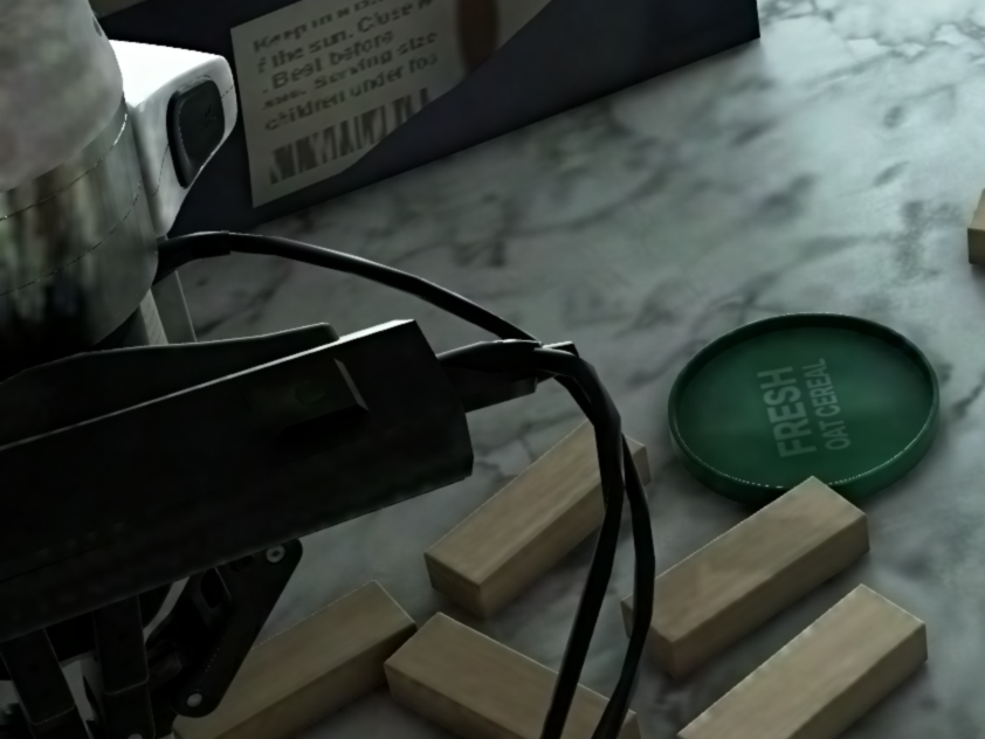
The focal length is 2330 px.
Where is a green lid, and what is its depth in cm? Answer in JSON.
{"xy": [833, 420], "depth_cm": 74.8}
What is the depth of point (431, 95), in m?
0.886
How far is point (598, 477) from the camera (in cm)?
72.7
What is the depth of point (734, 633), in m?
0.683
